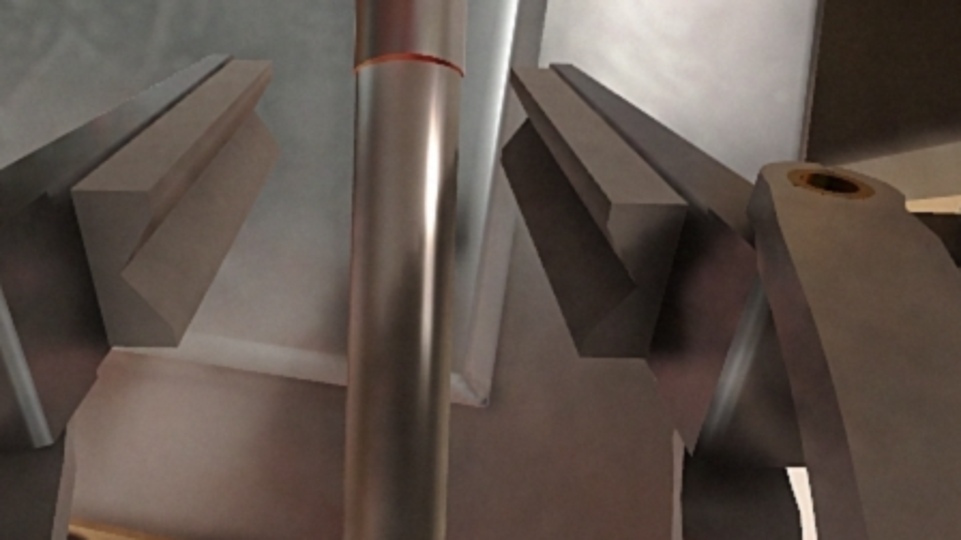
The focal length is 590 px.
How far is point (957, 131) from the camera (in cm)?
35.6
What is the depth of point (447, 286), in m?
0.107
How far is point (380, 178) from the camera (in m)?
0.111
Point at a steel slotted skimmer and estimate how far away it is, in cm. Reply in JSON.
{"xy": [408, 483], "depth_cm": 9.7}
